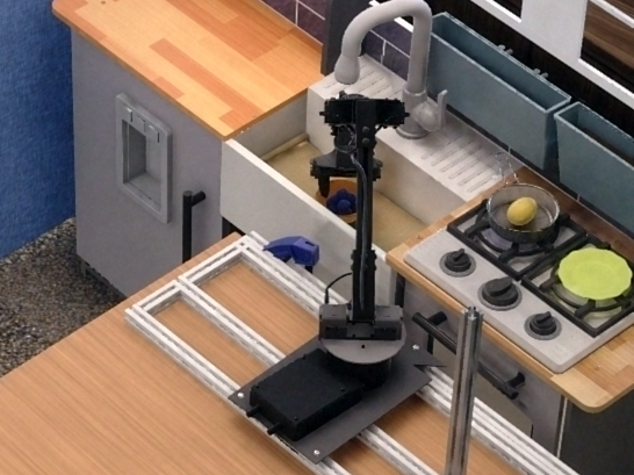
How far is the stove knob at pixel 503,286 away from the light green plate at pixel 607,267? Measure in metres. 0.15
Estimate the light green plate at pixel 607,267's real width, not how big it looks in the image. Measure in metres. 0.09
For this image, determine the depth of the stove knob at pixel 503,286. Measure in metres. 3.99
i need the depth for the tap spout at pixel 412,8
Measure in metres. 4.08
